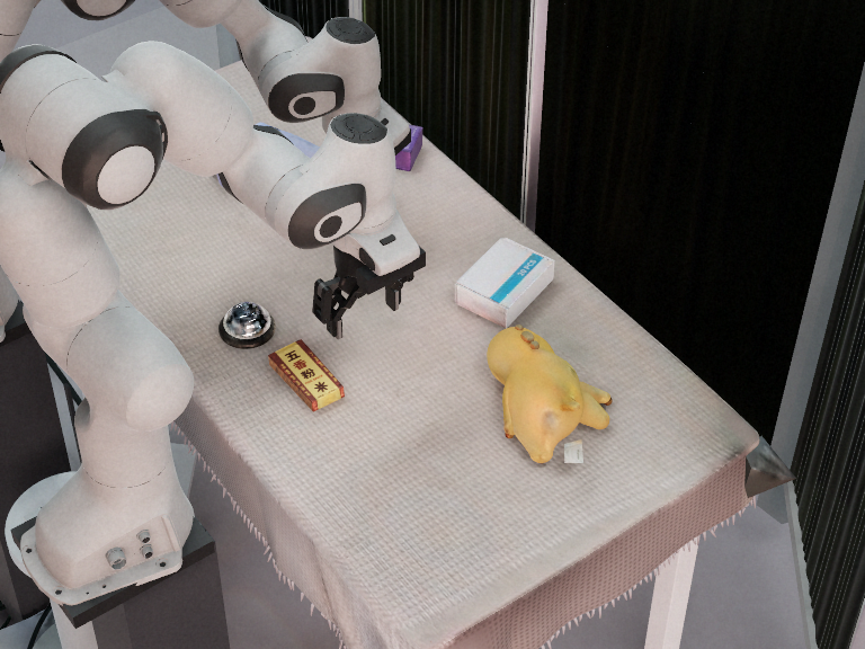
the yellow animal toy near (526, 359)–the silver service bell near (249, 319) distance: 0.42 metres
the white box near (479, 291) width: 0.14 metres
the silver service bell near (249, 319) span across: 0.07 metres
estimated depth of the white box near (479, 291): 2.52 metres
